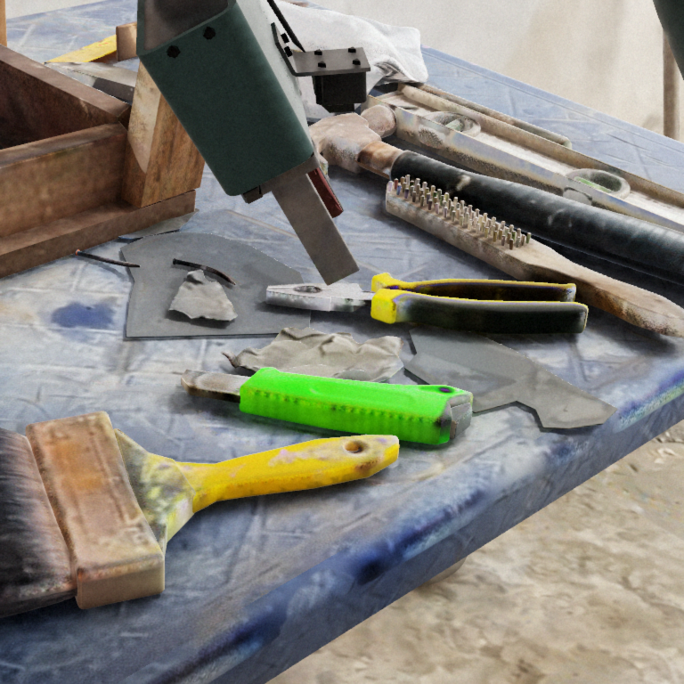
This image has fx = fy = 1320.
| the yellow handled paint brush at pixel <87, 525> observed depth | 58.3 cm |
| sensor-to-small grey-beige fragment at pixel <210, 301> distance | 79.5 cm |
| nearest to cam (pixel <671, 173>|the green utility knife at pixel <377, 414>) | the green utility knife at pixel <377, 414> |
| Euclidean distance the green utility knife at pixel <377, 414> to the small grey-beige fragment at pixel <210, 301> | 16.0 cm |
